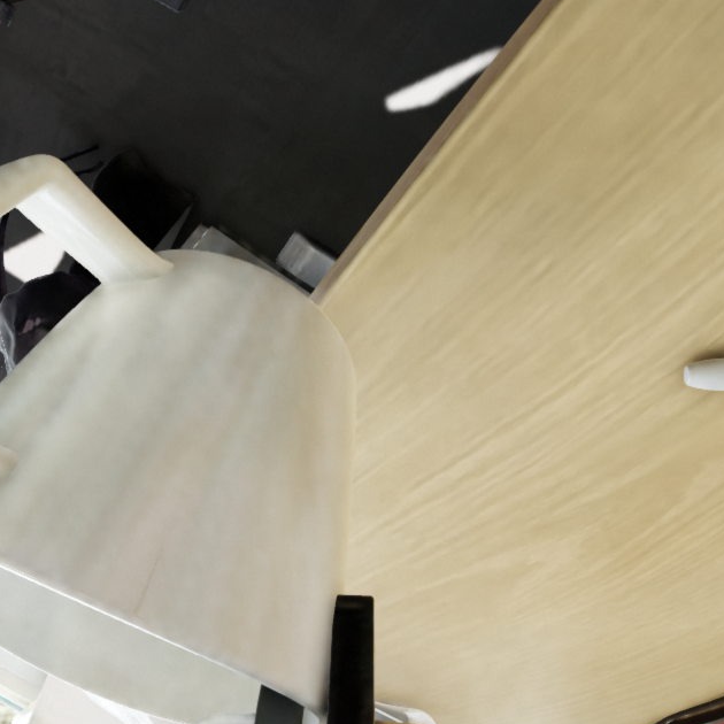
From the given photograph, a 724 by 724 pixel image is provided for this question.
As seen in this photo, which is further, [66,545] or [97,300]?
[97,300]

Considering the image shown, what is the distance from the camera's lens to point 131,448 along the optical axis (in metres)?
0.087

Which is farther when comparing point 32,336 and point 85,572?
point 32,336

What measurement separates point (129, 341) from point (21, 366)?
0.082 feet

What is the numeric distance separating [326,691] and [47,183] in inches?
3.82

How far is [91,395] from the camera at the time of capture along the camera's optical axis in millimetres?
93

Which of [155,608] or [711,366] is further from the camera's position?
[711,366]

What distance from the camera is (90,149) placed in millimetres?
1074

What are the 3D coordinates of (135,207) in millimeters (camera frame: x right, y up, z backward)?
(-427, 278, -1047)

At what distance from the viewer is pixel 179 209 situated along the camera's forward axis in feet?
3.588

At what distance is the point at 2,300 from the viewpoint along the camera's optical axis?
3.043ft

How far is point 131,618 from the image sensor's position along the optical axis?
0.227 ft

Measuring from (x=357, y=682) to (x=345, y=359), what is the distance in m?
0.075

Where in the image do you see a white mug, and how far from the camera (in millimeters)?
(175, 393), 98 millimeters

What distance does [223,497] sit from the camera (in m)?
0.090

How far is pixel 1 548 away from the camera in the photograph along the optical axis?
0.223 ft

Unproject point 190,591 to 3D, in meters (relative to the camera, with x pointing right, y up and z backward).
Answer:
(-0.023, -0.032, -0.076)

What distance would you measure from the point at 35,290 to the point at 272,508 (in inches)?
37.54
